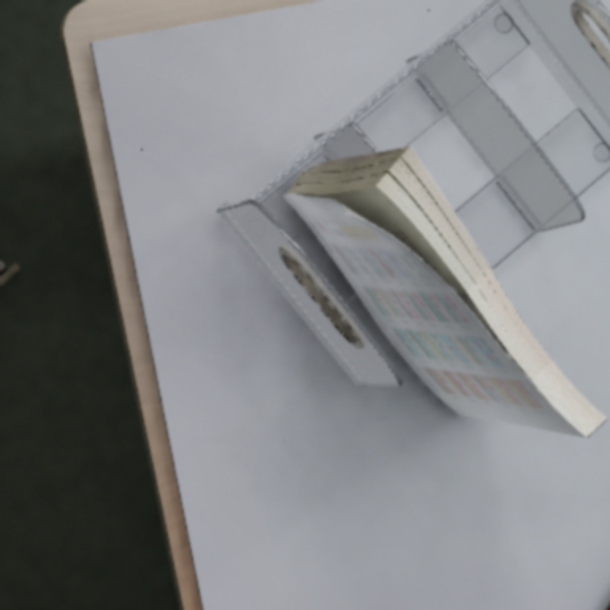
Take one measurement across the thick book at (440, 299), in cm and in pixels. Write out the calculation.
True span ≈ 19.5 cm
Opposite edges: (337, 158), (536, 429)
Span in pixels = √((536 − 337)² + (429 − 158)²) = 336 px
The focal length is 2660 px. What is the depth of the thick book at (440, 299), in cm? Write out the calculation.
Depth = focal length × true span ÷ span in pixels = 2660 × 19.5 ÷ 336 = 154.4 cm
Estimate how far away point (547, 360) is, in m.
1.448
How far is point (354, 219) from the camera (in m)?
1.486
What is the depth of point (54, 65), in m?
2.304
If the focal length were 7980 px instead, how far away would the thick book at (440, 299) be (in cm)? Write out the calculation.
Depth = focal length × true span ÷ span in pixels = 7980 × 19.5 ÷ 336 = 463.1 cm
